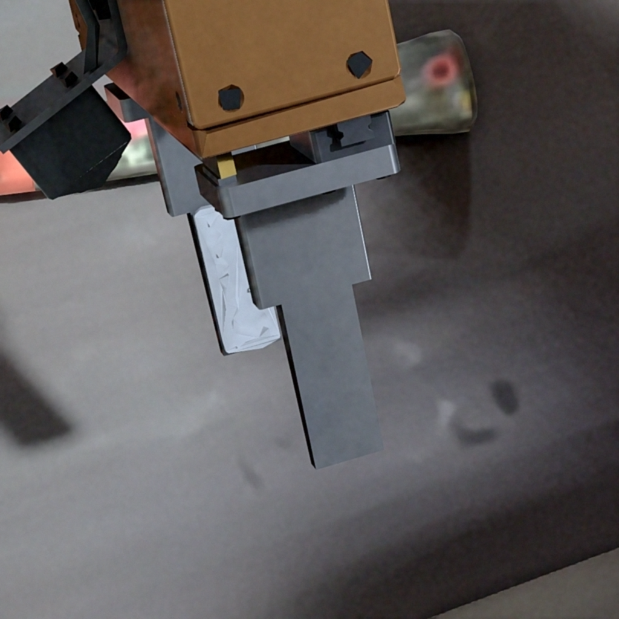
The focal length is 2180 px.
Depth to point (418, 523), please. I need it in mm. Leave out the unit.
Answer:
634
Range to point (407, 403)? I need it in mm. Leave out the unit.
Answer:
650
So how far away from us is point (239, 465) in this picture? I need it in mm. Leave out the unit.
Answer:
640
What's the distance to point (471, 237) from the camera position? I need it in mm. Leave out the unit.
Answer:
675
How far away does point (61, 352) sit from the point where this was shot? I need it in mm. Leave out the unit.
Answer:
655
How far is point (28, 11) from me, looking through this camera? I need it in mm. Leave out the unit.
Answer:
708
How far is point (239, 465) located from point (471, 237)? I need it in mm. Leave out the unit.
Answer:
104
